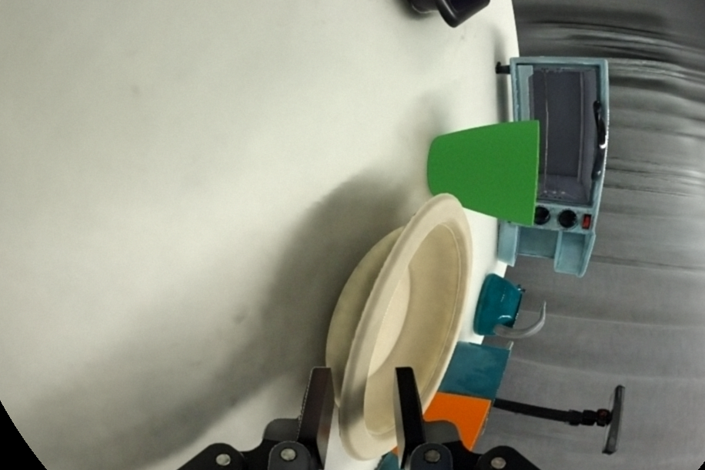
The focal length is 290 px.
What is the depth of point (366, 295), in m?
0.111
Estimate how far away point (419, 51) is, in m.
0.189
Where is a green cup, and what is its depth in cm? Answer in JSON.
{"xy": [487, 173], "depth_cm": 17.8}
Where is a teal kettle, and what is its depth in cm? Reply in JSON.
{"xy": [505, 302], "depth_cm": 45.3}
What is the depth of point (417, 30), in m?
0.184
